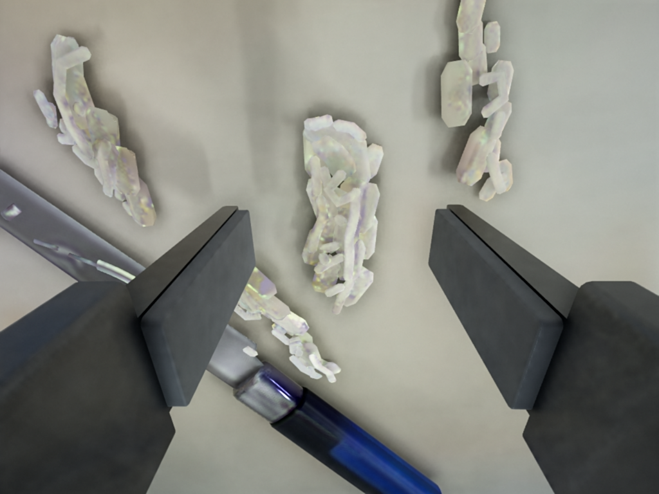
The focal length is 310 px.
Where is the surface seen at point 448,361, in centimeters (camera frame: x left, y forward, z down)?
(-5.4, 14.2, 5.2)

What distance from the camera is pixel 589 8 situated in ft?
0.28

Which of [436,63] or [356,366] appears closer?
[436,63]

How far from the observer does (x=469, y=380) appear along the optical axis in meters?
0.15

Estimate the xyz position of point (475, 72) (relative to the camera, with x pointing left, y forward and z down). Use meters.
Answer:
(-0.042, 0.090, -0.050)

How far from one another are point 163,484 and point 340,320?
0.525 ft

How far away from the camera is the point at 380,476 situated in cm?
15.3

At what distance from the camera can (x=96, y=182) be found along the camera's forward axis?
110 millimetres

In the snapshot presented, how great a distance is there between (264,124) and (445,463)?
19.5 cm

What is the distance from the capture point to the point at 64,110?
0.300ft

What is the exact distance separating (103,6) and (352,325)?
13.4cm

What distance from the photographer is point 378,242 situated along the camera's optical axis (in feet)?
0.39

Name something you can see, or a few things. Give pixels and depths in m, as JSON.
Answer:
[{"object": "shredded food", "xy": [258, 292], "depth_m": 0.120}, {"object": "silver knife", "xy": [340, 442], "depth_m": 0.145}]

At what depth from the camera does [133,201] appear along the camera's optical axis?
0.11m

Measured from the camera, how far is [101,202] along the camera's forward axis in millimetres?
113

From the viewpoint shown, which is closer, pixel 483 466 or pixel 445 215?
pixel 445 215

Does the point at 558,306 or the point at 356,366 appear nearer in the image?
the point at 558,306

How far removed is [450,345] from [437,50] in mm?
113
